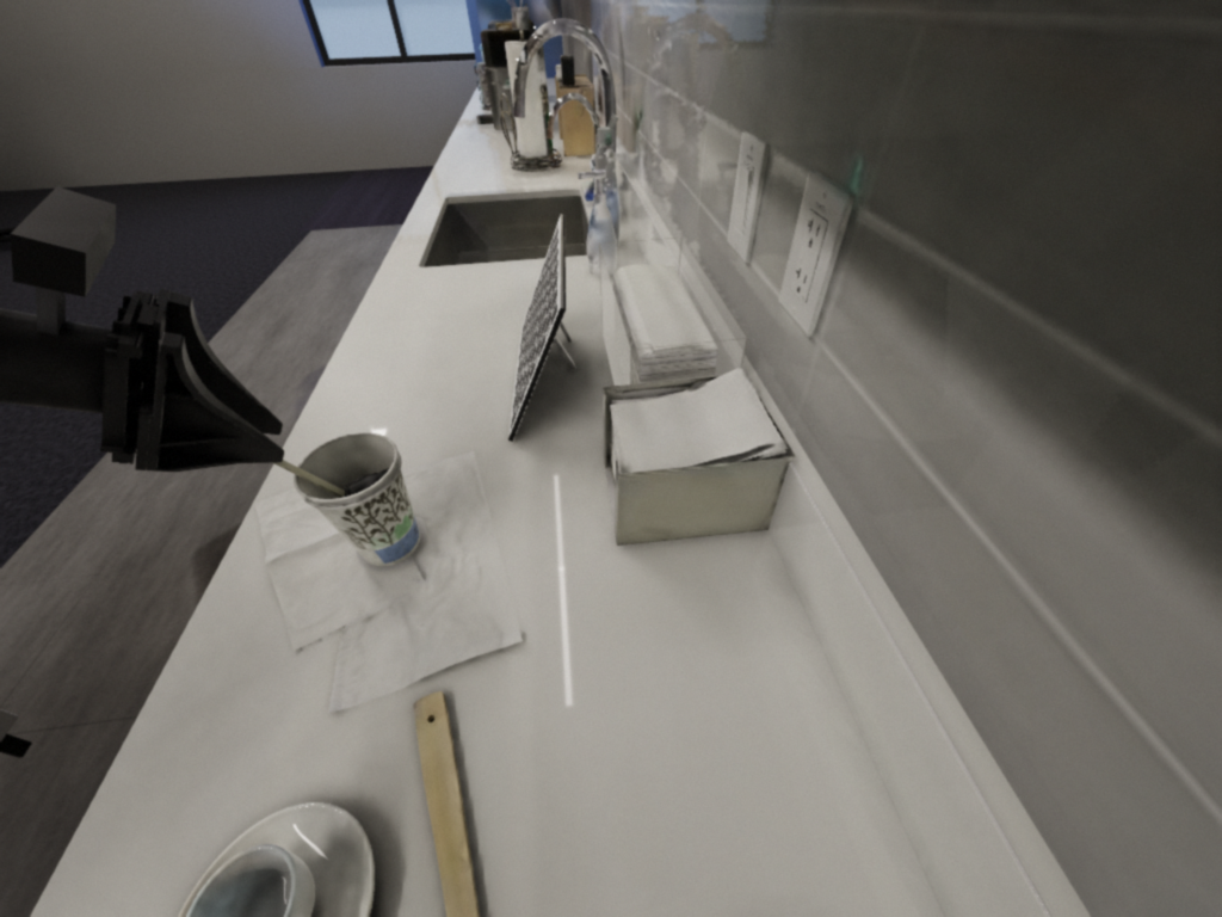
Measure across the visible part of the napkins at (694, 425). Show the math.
Actual span: about 15.8 cm
Opposite edges: (615, 445), (764, 408)
Span in the image = sqrt((764 - 615)^2 + (445 - 408)^2) = 154 px
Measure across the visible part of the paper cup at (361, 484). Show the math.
Actual span: about 13.5 cm
Opposite edges: (321, 445), (419, 539)
Span in the image = sqrt((419 - 321)^2 + (539 - 445)^2) = 136 px
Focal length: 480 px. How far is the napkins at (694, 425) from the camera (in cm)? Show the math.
Distance = focal length * actual span / span in the image = 480 * 15.8 / 154 = 49.2 cm
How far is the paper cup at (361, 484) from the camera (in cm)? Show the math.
Distance = focal length * actual span / span in the image = 480 * 13.5 / 136 = 47.6 cm
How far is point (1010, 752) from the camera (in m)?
0.266
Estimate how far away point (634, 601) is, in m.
0.467
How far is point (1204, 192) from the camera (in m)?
0.163
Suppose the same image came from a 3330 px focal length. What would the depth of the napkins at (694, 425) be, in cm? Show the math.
Distance = focal length * actual span / span in the image = 3330 * 15.8 / 154 = 341.6 cm
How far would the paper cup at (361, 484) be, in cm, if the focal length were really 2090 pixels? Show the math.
Distance = focal length * actual span / span in the image = 2090 * 13.5 / 136 = 207.5 cm
